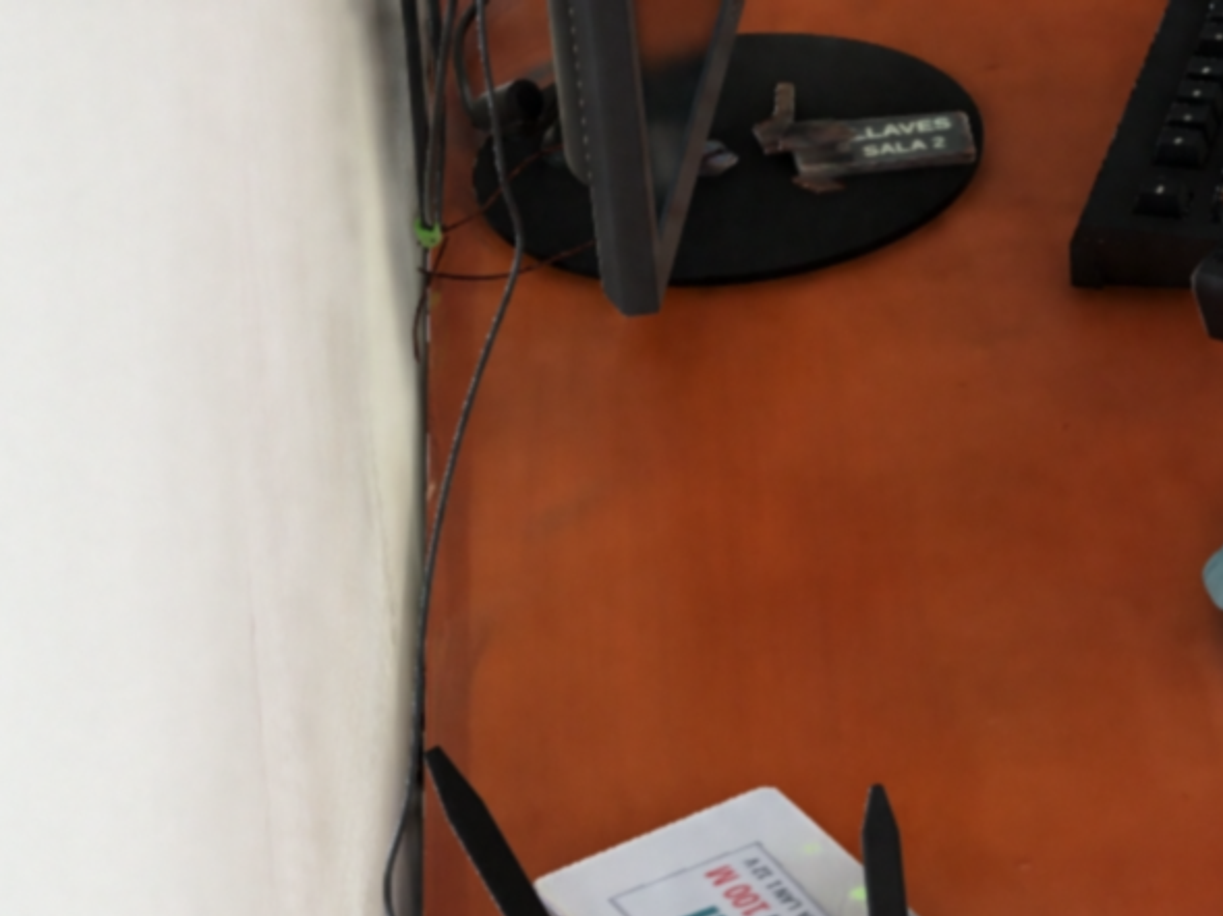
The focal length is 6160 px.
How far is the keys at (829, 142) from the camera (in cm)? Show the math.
Physical span ≈ 7.9 cm
Opposite edges: (752, 130), (951, 163)
Span in the image = √((951 − 752)² + (163 − 130)²) = 202 px
Distance = focal length × physical span ÷ span in the image = 6160 × 7.9 ÷ 202 = 240.9 cm
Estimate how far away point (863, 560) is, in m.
2.167
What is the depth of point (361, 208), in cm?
215.9
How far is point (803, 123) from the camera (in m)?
2.405
